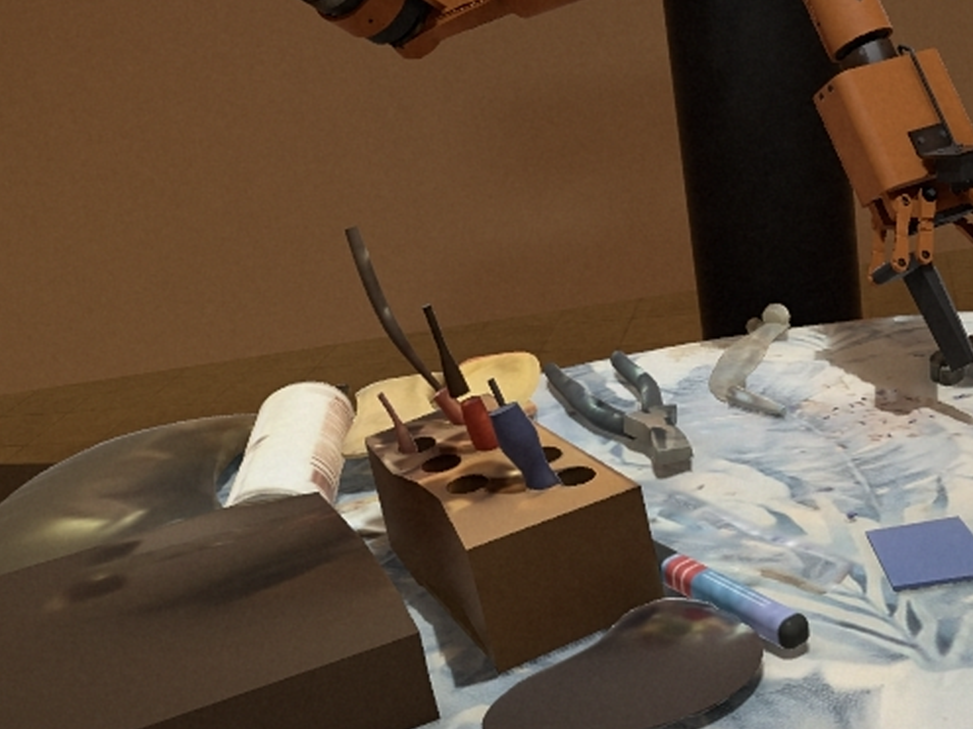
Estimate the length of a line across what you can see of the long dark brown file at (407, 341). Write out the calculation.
Actual size ~ 12.6 cm
Edge pixels: (345, 234), (456, 425)
Size in pixels = sqrt((456 - 345)**2 + (425 - 234)**2) = 221 px
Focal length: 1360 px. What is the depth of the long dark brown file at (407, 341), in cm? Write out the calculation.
Distance = focal length * actual size / size in pixels = 1360 * 12.6 / 221 = 77.5 cm
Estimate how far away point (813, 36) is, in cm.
116.6
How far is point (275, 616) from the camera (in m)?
0.658
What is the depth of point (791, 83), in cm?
117.1
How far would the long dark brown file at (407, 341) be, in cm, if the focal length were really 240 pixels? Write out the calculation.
Distance = focal length * actual size / size in pixels = 240 * 12.6 / 221 = 13.7 cm
